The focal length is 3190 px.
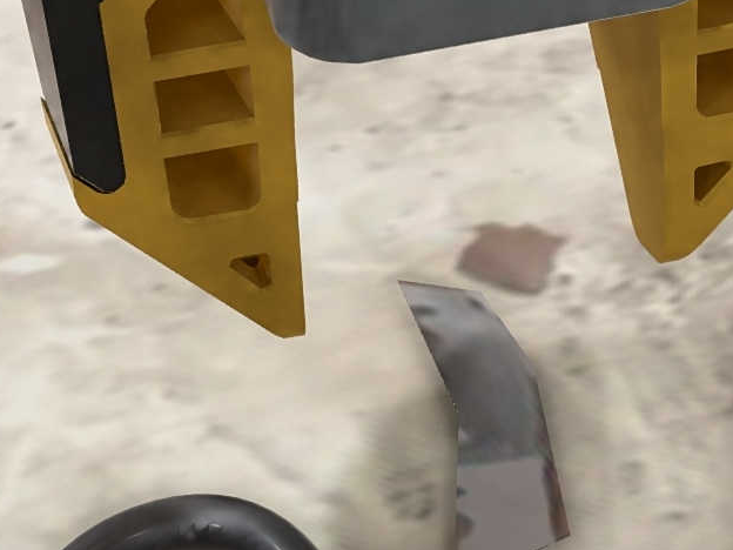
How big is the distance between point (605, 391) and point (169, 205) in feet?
0.290

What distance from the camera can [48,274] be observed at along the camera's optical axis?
0.443 meters

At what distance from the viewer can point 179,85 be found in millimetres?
372

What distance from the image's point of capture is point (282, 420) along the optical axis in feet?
1.391

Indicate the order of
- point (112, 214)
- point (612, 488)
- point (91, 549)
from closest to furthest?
point (112, 214) → point (91, 549) → point (612, 488)

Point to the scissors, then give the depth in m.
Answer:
(187, 545), 0.390 m

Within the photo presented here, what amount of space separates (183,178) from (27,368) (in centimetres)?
6.4

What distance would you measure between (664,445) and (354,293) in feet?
0.163

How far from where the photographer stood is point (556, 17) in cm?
28.3

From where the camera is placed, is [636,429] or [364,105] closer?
[636,429]

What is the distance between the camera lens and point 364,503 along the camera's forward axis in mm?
414

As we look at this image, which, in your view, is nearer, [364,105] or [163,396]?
[163,396]

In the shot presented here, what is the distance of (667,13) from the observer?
0.359m

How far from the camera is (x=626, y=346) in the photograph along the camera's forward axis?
431 mm

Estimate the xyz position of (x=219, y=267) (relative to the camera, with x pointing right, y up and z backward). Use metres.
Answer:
(-0.017, 0.001, -0.367)

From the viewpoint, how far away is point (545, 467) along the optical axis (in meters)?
0.414

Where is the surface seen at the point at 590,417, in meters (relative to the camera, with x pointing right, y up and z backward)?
(0.030, -0.019, -0.423)

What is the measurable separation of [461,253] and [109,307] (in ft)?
0.162
